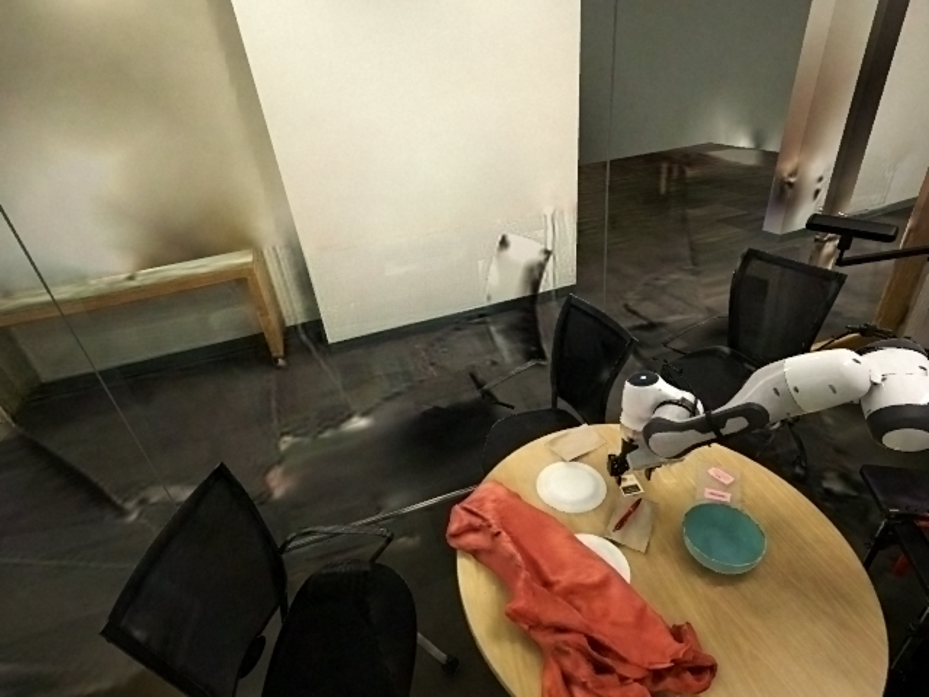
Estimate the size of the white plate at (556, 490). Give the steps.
Real size ≈ 19.0 cm
Edge pixels: (537, 487), (606, 487)
Size in the image = 606 − 537 = 69 px
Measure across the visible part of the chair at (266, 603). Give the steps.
Real size ≈ 70.5 cm
Edge pixels: (143, 554), (415, 662)
Size in the image = √((415 − 143)² + (662 − 554)²) = 293 px
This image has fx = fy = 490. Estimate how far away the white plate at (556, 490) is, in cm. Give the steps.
Depth = focal length × real size ÷ size in the image = 490 × 19.0 ÷ 69 = 134.9 cm
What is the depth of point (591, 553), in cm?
110.5
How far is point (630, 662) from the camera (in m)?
0.908
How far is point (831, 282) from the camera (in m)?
1.919
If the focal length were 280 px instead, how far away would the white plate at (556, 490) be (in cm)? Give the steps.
Depth = focal length × real size ÷ size in the image = 280 × 19.0 ÷ 69 = 77.1 cm
